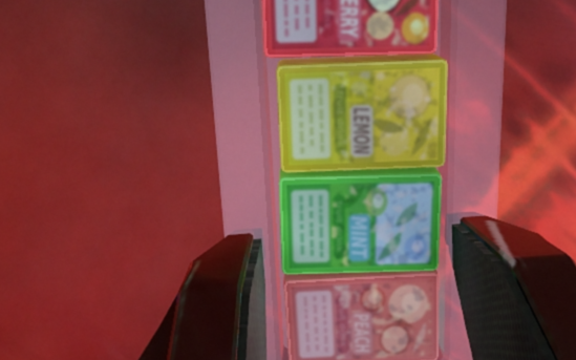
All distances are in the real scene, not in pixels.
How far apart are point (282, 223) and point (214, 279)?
0.079 feet

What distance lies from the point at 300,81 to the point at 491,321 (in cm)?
4.2

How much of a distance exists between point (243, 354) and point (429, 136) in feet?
0.150

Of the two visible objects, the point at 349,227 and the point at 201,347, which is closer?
the point at 201,347

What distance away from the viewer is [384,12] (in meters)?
0.092

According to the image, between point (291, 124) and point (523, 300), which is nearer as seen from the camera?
point (523, 300)

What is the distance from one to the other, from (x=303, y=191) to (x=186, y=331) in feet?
0.115

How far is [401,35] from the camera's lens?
0.093m

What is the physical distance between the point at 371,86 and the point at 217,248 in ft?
0.107

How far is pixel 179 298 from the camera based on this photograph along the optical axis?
76mm

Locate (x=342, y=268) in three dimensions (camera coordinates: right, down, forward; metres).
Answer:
(0.009, 0.014, 0.104)

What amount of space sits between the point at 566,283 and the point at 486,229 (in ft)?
0.069

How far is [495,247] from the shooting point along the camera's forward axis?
84mm

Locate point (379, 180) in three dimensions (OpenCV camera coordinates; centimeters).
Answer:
(1.4, 0.0, 10.0)

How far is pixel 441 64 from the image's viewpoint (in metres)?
0.094

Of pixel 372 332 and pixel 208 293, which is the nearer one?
pixel 208 293

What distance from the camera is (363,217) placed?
101mm

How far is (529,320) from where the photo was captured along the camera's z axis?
0.069m

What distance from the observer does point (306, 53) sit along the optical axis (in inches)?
3.71

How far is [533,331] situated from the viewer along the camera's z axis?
0.223 ft

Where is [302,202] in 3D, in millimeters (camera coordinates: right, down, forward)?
(2, 3, 101)
